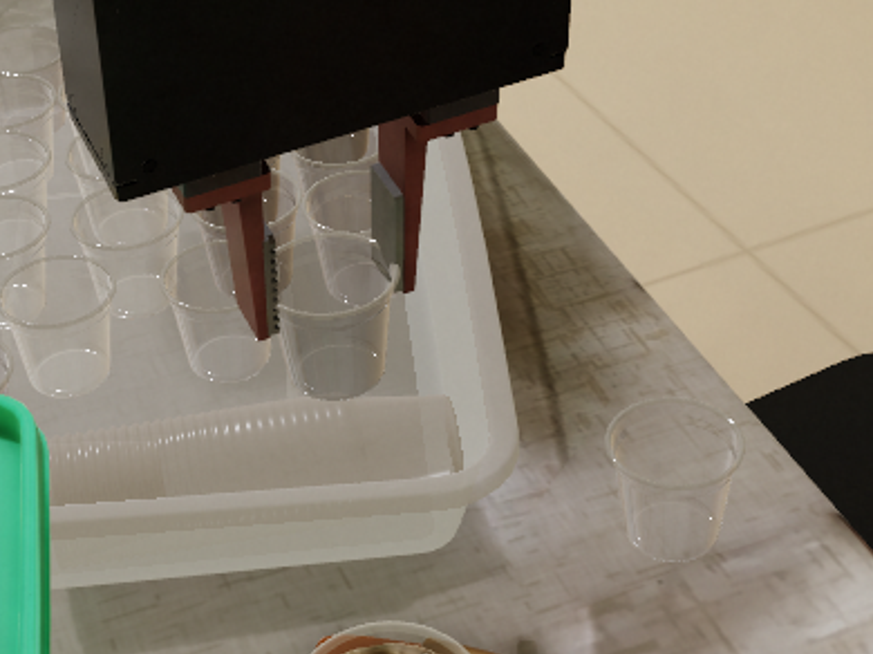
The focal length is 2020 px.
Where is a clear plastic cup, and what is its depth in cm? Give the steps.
Location: (334, 341)
Edges: (332, 400), (339, 233)
Apparent size = √((339 - 332)² + (400 - 233)²) = 167 px
Physical size ≈ 5.4 cm
Depth = focal length × physical size / apparent size = 2020 × 5.4 / 167 = 65.3 cm
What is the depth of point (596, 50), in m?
2.518
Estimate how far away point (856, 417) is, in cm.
145.1
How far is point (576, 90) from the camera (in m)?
2.442
